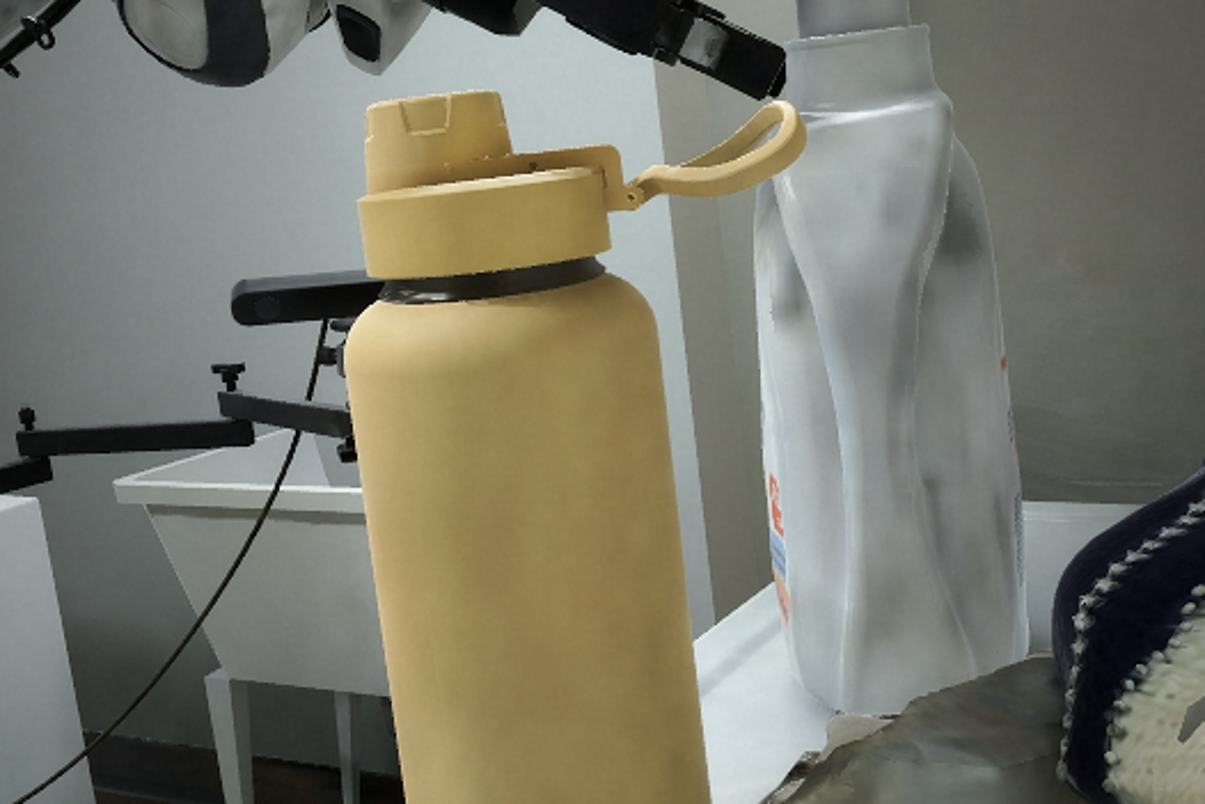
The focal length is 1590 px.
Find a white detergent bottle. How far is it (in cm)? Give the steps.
Pixel: (933, 505)
Edge pixels: (760, 382), (1005, 361)
Size in pixels = sqrt((1005 - 760)^2 + (382 - 361)^2) = 246 px
Real size: about 9.7 cm
Distance from the camera = focal length * real size / size in pixels = 1590 * 9.7 / 246 = 62.7 cm
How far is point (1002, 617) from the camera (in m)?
0.64
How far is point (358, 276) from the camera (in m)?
1.21
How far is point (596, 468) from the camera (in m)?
0.42
